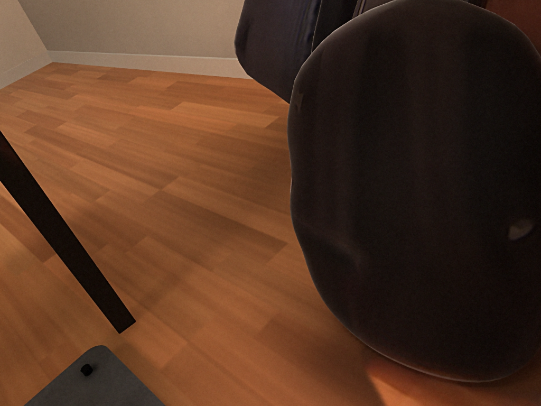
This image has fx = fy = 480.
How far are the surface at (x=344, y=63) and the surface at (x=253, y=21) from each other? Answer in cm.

Approx. 31.7 cm

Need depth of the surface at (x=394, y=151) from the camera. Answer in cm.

Approx. 51.2 cm

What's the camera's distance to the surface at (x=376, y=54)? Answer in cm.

Approx. 54.0 cm

